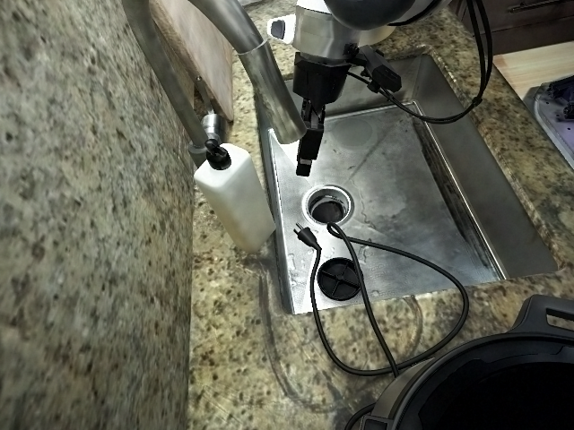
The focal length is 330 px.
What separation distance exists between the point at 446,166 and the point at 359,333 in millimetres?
467

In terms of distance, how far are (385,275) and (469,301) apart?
0.635 ft

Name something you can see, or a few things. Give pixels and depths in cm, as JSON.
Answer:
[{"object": "white soap bottle", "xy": [250, 222], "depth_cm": 44.3}, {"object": "black power cord", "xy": [312, 240], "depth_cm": 50.0}]

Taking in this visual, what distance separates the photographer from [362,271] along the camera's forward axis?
0.620 meters

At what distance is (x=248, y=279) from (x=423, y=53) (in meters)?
0.619

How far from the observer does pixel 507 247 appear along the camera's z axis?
55.9cm

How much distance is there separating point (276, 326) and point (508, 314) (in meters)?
0.296

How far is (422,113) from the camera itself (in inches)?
31.31

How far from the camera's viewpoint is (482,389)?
1.103 feet

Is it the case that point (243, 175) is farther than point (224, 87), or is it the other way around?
point (224, 87)

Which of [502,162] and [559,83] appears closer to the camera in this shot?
[502,162]

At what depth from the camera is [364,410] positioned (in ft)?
1.196

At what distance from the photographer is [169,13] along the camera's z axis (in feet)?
1.556

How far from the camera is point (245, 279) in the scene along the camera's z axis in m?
0.481

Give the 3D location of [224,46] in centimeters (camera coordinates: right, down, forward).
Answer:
(-13.7, -37.1, 71.5)

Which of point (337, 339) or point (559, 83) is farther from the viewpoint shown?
point (559, 83)

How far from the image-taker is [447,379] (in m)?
0.214

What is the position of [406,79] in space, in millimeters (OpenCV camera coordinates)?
(282, -320, 767)
